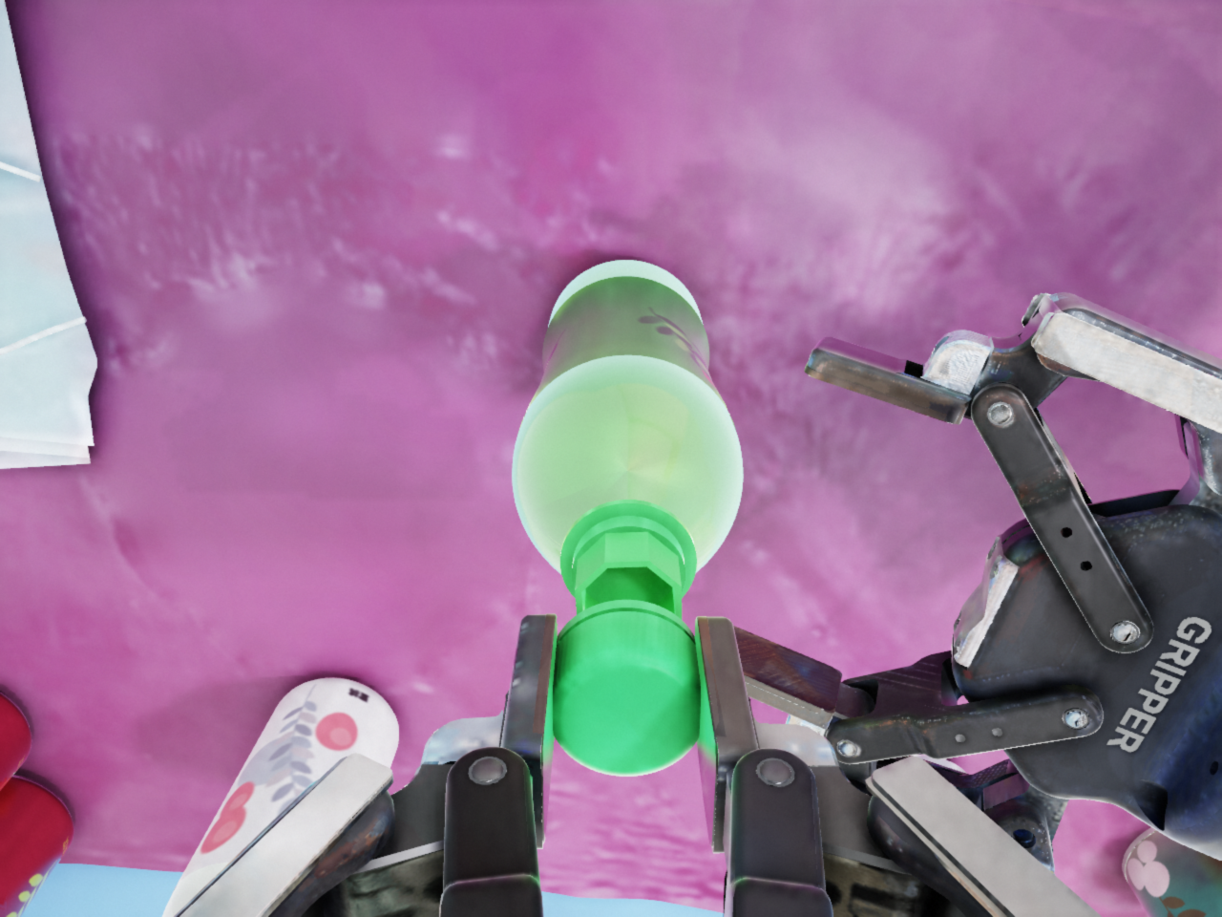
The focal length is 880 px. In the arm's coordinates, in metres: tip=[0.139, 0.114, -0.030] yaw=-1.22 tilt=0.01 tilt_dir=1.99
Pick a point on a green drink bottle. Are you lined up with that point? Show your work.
Green drink bottle: pixel (603, 499)
Where the gripper would land: (625, 569)
Offset right in the image ≈ -0.005 m
Offset up in the image ≈ 0.012 m
Image right, in the arm's axes = (cos(yaw), sin(yaw)) = (cos(-1.22), sin(-1.22)) = (0.344, -0.939)
Image up, in the arm's axes = (-sin(yaw), cos(yaw)) = (0.939, 0.344)
Move = offset right × image right + offset up × image up = -0.005 × (0.344, -0.939) + 0.012 × (0.939, 0.344) = (0.010, 0.009) m
Goal = tip + move = (0.139, 0.114) + (0.010, 0.009) = (0.149, 0.123) m
Distance to move = √(0.010² + 0.009²) = 0.013 m
Lined up (within 0.02 m)? 0.013 < 0.02, so yes
